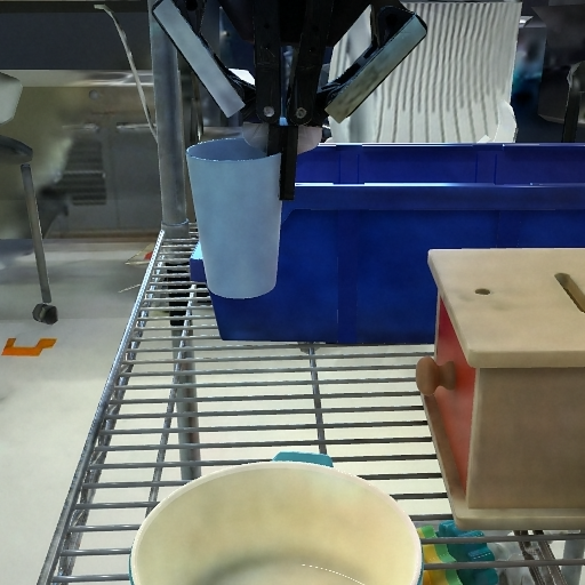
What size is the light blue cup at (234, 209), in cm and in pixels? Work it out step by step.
Physical size ≈ 8.4 cm
Edge pixels: (233, 138), (237, 298)
Size in pixels = √((237 − 233)² + (298 − 138)²) = 160 px
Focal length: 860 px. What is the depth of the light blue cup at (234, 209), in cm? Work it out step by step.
Distance from the camera = focal length × physical size ÷ size in pixels = 860 × 8.4 ÷ 160 = 45.1 cm
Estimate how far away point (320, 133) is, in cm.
41.6
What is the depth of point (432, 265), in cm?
54.4
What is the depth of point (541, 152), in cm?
72.3
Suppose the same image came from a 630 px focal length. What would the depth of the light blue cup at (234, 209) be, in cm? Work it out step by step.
Distance from the camera = focal length × physical size ÷ size in pixels = 630 × 8.4 ÷ 160 = 33.1 cm
